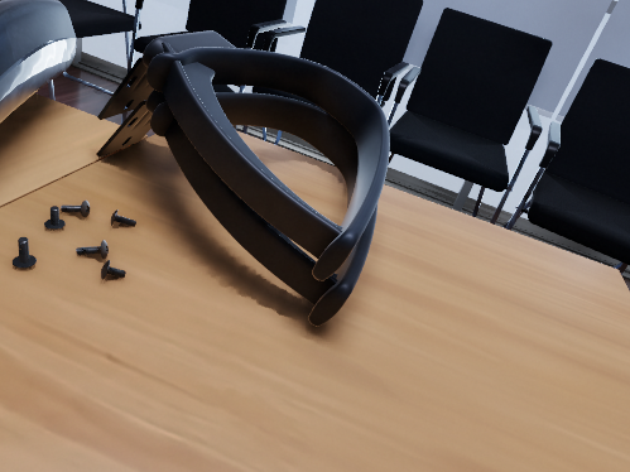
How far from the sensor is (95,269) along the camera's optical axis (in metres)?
0.36

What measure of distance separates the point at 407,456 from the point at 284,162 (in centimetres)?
39.8

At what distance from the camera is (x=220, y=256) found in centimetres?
41.4

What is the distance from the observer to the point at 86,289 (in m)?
0.34

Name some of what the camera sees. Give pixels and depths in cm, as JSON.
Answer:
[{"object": "black armrest", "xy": [183, 59], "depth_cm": 39.8}]

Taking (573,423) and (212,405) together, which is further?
(573,423)

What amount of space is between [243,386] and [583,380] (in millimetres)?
288

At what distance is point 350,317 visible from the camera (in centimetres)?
39.1

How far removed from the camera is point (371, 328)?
1.266 ft

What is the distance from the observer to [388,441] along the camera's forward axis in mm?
304

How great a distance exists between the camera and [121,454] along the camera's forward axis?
0.844 ft

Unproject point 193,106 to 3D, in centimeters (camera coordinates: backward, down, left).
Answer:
(-36.6, -10.2, 9.5)

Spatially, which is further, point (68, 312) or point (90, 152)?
point (90, 152)

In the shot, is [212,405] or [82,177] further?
[82,177]

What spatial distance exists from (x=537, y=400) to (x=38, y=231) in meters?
0.41

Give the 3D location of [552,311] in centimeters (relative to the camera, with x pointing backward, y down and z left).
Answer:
(-47.4, 7.5, -24.0)

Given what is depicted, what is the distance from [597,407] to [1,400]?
412 mm

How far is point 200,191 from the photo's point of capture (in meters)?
0.39
